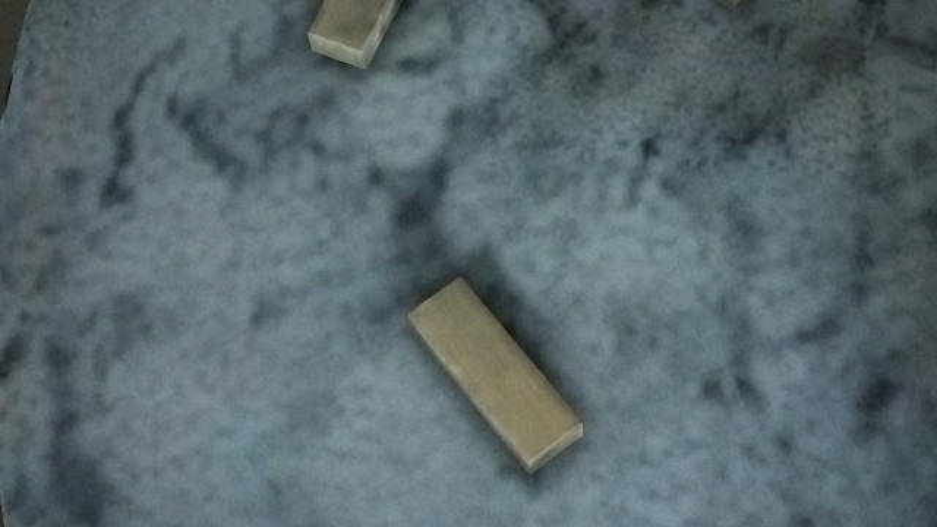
Before I do anything, I need to know how wide the wooden block at pixel (461,344) is. Report lengths in centimeters.
Just about 2.7 cm.
How far does the camera sit from the wooden block at pixel (461,344)? Report lengths in centimeters.
The depth is 60.7 cm.
